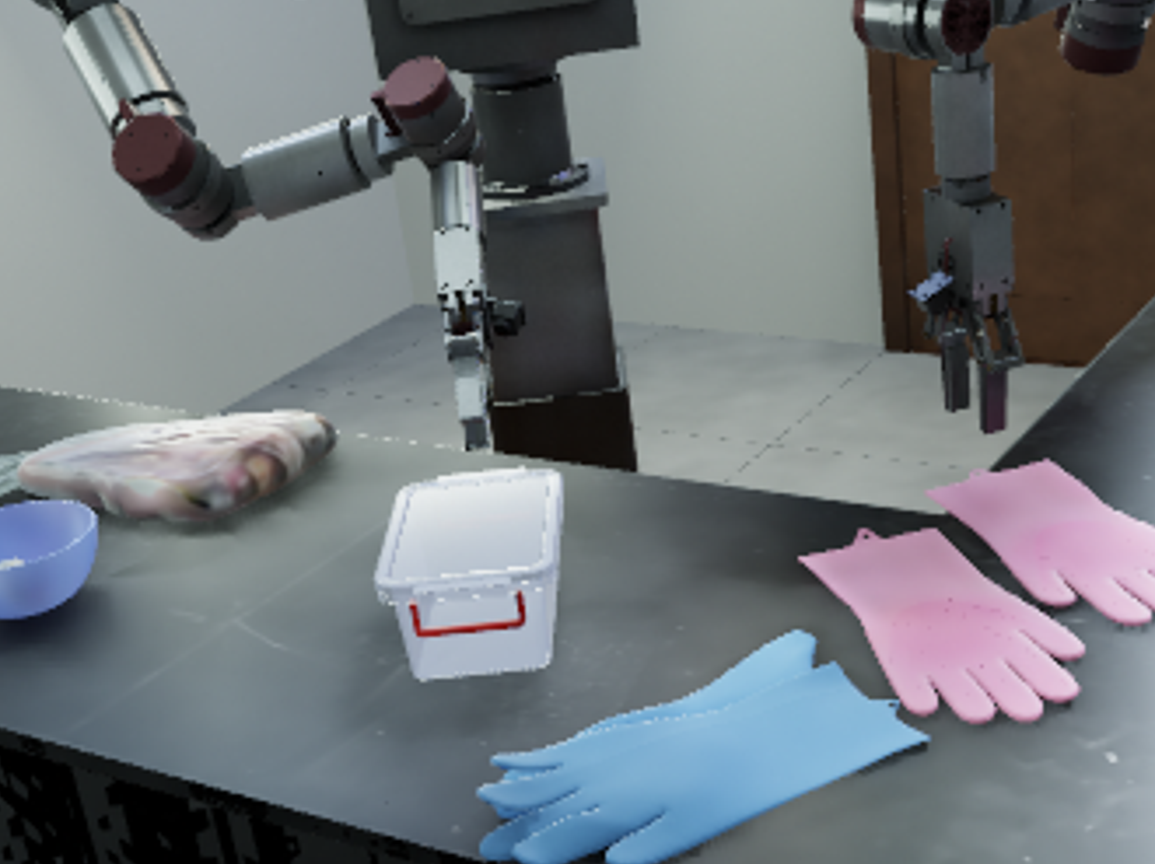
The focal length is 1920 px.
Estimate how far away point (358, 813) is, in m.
1.381
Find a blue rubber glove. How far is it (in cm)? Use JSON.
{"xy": [820, 715], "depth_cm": 141.0}
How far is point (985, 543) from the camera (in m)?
1.640
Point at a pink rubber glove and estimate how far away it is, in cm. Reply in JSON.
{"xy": [915, 641], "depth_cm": 149.0}
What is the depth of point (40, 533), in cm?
182.1
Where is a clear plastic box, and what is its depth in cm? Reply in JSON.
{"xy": [474, 634], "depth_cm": 152.2}
